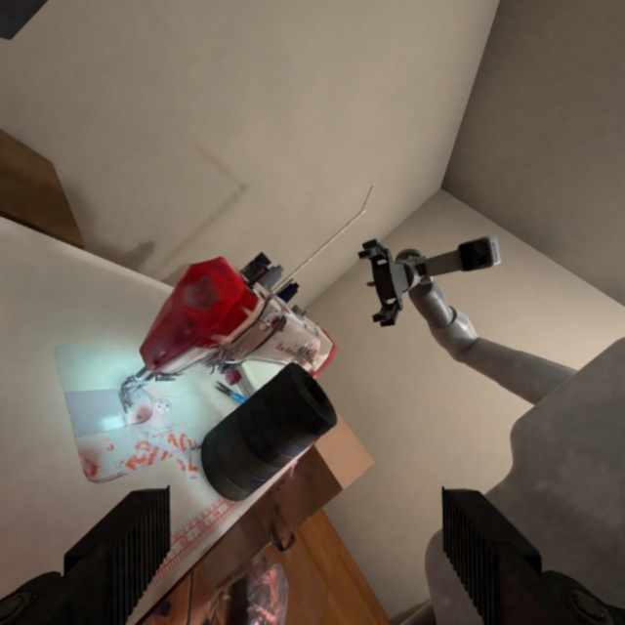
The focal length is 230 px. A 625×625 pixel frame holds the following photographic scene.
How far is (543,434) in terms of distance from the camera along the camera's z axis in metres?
0.234

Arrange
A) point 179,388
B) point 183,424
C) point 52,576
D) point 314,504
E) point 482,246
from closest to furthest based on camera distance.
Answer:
point 52,576 → point 482,246 → point 183,424 → point 179,388 → point 314,504

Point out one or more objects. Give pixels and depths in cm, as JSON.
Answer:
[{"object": "black tape roll", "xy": [229, 447], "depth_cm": 31.5}]

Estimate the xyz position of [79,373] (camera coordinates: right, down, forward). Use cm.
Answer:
(-27.9, 7.3, 27.7)

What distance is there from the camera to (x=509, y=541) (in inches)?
1.79

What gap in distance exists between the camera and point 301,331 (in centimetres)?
41.4

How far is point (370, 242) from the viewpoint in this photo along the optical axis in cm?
29.0

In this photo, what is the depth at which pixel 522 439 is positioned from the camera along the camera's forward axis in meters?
0.256

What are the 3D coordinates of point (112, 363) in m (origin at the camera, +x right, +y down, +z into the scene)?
(-0.277, 0.071, 0.322)

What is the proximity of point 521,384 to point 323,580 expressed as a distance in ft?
5.697

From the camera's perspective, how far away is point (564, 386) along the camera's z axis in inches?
10.72

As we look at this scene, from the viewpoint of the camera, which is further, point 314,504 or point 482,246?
point 314,504

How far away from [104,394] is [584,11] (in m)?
1.998

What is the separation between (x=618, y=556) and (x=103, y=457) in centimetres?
40.8

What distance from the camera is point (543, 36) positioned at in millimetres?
1065

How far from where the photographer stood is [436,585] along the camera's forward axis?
20.7 centimetres

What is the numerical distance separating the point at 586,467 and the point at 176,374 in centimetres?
40.1

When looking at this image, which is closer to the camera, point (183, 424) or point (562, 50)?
point (183, 424)
